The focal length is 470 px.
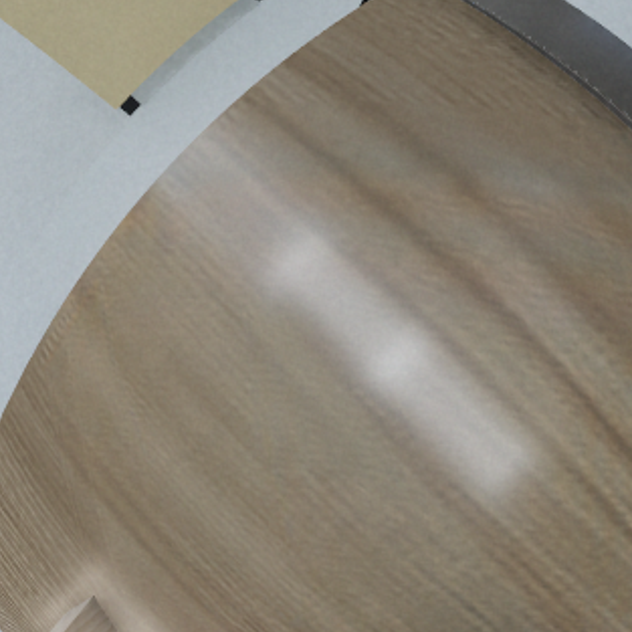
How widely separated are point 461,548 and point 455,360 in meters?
0.067

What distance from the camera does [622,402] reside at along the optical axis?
0.450 ft

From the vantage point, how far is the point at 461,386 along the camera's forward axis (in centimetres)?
15.2

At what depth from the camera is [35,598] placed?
189 mm

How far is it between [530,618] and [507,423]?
0.077 m

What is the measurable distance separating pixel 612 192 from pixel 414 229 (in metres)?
0.077

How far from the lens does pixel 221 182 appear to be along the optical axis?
0.186m

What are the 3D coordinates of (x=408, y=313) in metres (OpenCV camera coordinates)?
(0.032, -0.001, 0.160)

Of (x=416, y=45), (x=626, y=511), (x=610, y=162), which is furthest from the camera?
(x=416, y=45)

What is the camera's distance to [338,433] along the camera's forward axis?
0.525 feet

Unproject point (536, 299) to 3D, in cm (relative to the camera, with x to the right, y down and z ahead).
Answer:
(7.5, -0.8, 15.0)

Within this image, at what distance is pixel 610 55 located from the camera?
15.3 cm

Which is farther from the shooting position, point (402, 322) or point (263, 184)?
point (263, 184)

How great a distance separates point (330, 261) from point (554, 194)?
85 millimetres

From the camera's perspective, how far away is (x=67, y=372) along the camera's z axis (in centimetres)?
19.4

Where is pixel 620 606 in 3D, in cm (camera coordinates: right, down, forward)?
(11.3, 10.7, 12.4)

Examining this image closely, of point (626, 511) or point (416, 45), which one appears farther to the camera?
point (416, 45)

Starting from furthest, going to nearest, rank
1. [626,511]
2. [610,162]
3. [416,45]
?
[416,45] → [610,162] → [626,511]

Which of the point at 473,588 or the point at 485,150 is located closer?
the point at 473,588

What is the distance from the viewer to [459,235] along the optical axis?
160mm

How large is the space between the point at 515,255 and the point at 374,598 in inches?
5.36

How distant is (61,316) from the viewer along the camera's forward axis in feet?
0.651

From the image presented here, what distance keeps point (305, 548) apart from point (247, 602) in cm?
3.7
